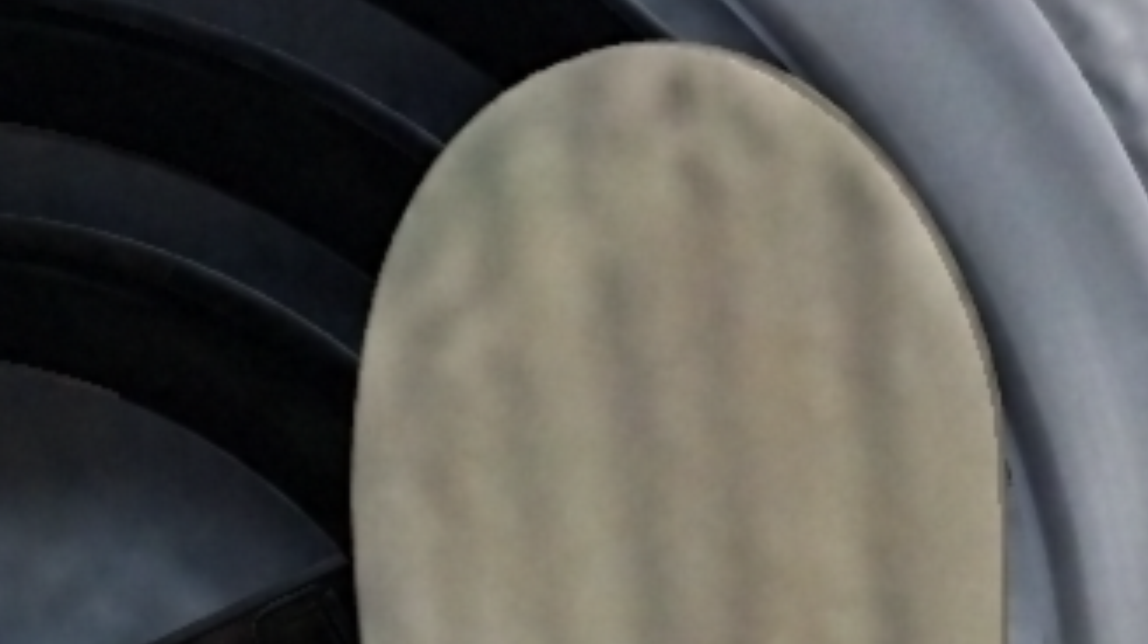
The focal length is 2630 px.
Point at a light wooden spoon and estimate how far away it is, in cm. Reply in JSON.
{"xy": [757, 386], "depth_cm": 12.2}
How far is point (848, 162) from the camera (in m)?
0.12
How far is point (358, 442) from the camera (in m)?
0.12
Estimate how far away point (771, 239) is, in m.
0.12
